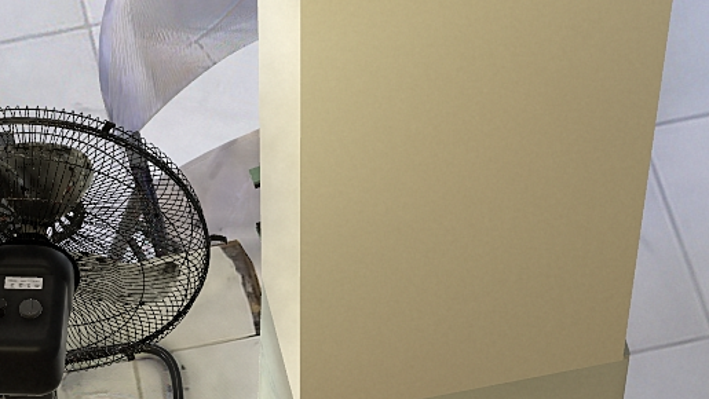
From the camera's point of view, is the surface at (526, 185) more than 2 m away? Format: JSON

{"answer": true}

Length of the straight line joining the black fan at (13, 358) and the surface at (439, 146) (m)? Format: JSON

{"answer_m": 1.00}

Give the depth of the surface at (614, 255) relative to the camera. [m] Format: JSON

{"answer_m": 3.50}

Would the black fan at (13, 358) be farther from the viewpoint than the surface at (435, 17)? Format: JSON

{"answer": true}

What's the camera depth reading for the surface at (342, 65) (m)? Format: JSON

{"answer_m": 3.15}

